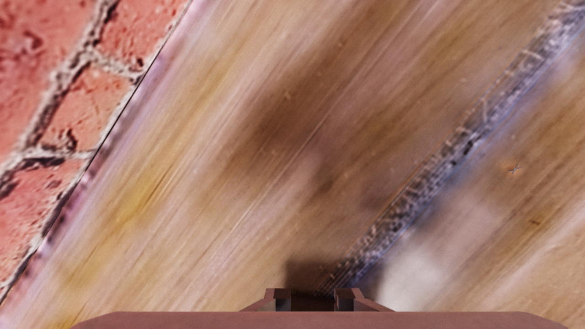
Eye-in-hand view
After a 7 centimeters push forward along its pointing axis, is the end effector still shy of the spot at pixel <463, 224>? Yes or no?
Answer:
No.
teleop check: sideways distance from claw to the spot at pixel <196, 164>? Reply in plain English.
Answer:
The left/right displacement of the spot at pixel <196, 164> relative to the tool tip is 10.5 centimeters to the left.
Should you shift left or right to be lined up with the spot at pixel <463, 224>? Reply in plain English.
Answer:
Relative to the gripper, the spot at pixel <463, 224> is on the right.
